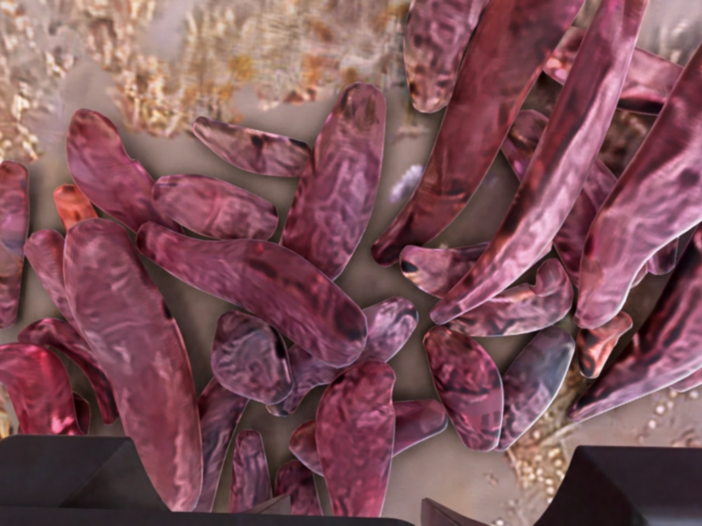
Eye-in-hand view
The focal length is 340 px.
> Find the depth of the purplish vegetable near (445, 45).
15.1 cm.
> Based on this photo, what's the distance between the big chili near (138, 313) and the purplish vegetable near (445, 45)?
18.2 cm.
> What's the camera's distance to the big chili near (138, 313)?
14.8 cm.
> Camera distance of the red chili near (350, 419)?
14.5 cm.
